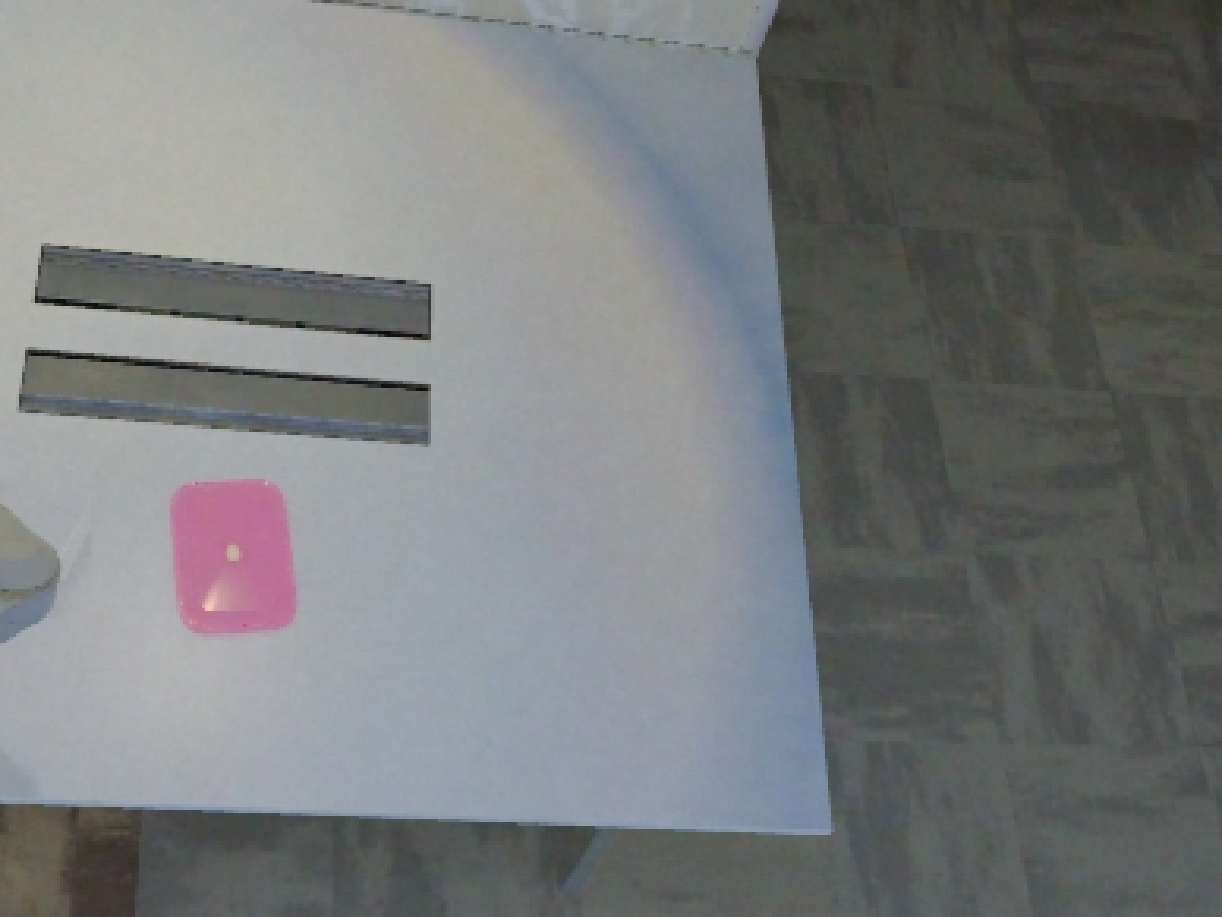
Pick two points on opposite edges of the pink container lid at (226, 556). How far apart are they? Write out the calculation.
Physical size ≈ 16.8 cm
Endpoints: (173, 561), (292, 552)
Apparent size = sqrt((292 - 173)^2 + (561 - 552)^2) = 119 px
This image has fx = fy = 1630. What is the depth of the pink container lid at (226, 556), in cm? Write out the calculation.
Depth = focal length * physical size / apparent size = 1630 * 16.8 / 119 = 230.1 cm
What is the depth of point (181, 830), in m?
3.23
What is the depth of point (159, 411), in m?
2.44
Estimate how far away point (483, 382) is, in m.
2.58
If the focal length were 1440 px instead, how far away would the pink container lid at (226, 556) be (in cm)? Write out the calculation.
Depth = focal length * physical size / apparent size = 1440 * 16.8 / 119 = 203.3 cm
